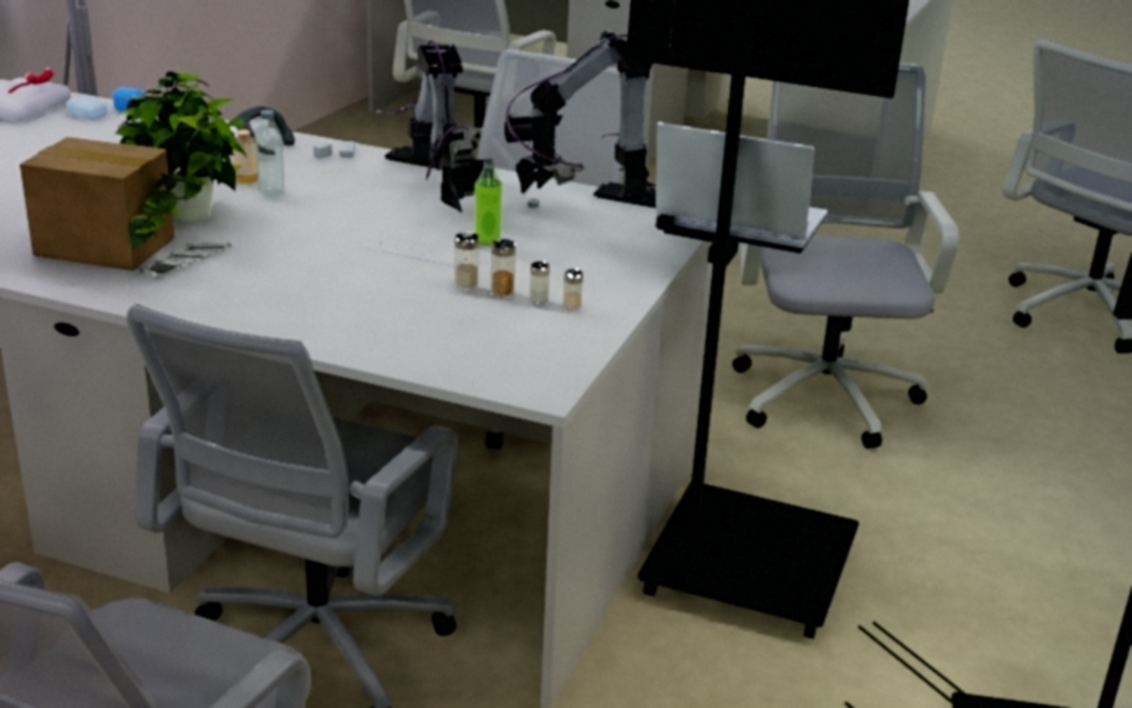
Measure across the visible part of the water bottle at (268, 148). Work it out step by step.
Actual span ≈ 20.3 cm
Edge pixels: (267, 119), (271, 197)
Apparent span = sqrt((271 - 267)^2 + (197 - 119)^2) = 78 px
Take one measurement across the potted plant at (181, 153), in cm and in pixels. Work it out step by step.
Actual span ≈ 37.6 cm
Edge pixels: (170, 70), (192, 224)
Apparent span = sqrt((192 - 170)^2 + (224 - 70)^2) = 156 px
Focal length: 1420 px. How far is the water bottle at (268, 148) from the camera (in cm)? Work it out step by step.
Depth = focal length * actual span / apparent span = 1420 * 20.3 / 78 = 369.6 cm
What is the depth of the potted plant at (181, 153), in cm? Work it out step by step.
Depth = focal length * actual span / apparent span = 1420 * 37.6 / 156 = 342.3 cm
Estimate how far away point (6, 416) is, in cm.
411.6
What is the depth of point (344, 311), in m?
3.13
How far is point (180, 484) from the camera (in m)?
2.89
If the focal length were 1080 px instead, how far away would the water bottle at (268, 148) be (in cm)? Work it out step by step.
Depth = focal length * actual span / apparent span = 1080 * 20.3 / 78 = 281.1 cm
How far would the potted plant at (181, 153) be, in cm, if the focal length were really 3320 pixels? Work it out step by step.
Depth = focal length * actual span / apparent span = 3320 * 37.6 / 156 = 800.2 cm
